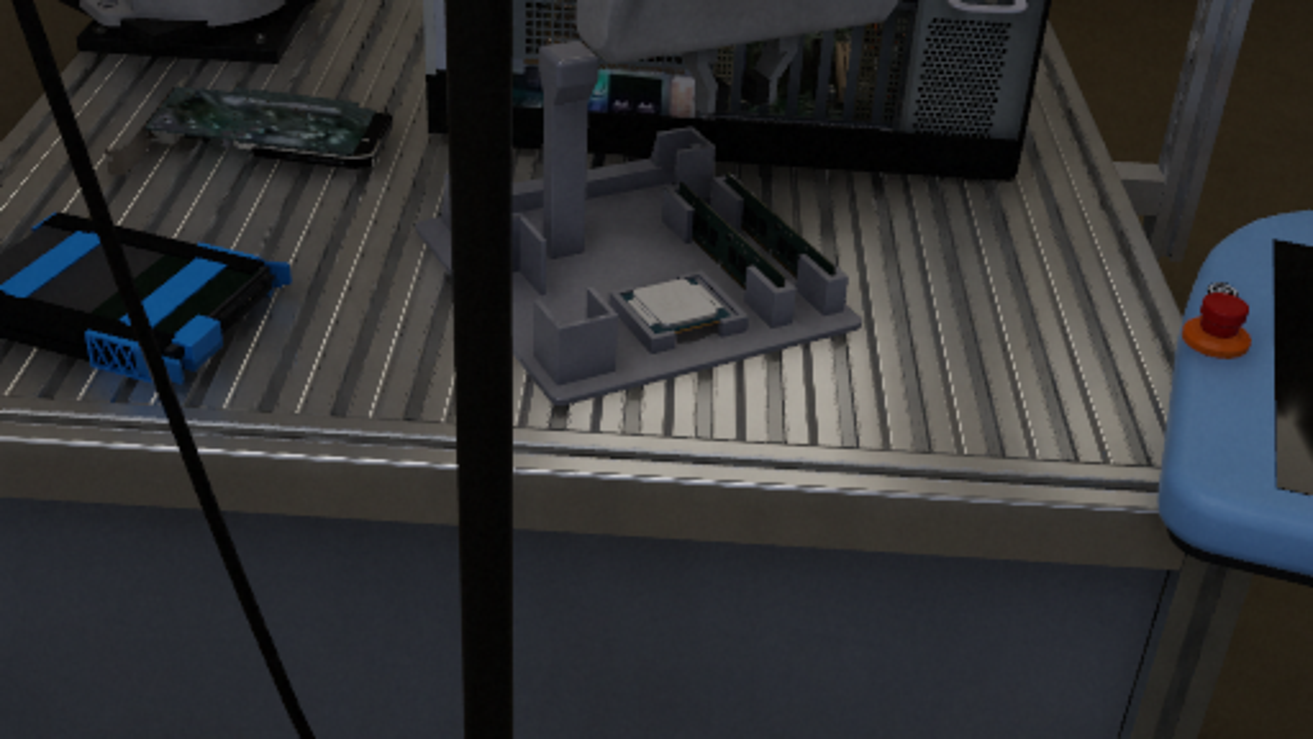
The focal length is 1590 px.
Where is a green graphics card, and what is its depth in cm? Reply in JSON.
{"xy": [273, 121], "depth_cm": 113.0}
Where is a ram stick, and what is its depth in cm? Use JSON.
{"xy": [716, 229], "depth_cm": 100.9}
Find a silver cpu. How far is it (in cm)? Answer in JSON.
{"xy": [657, 306], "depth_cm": 94.5}
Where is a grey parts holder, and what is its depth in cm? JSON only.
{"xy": [601, 245], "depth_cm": 102.9}
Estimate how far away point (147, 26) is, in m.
1.238
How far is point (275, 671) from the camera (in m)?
0.664
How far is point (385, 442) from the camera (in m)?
0.866
